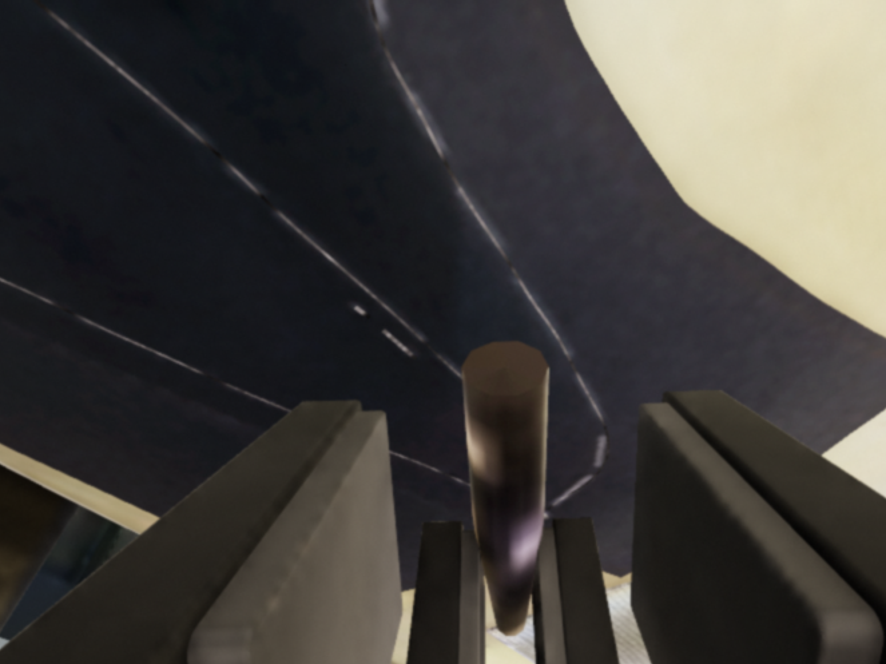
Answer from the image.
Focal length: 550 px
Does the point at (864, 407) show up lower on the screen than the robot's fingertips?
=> no
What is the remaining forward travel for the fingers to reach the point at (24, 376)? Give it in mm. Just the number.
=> 149
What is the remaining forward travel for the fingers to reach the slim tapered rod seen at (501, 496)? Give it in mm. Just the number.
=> 10
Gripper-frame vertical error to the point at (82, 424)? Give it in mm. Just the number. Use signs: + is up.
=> -47
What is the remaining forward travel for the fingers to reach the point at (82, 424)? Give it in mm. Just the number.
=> 161
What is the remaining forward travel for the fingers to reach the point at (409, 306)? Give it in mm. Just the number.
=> 138
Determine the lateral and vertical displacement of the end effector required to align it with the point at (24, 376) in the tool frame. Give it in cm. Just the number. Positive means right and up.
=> -18.3, -2.3
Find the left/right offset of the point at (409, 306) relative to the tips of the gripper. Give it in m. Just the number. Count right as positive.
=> -0.032
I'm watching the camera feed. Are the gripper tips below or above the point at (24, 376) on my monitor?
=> below
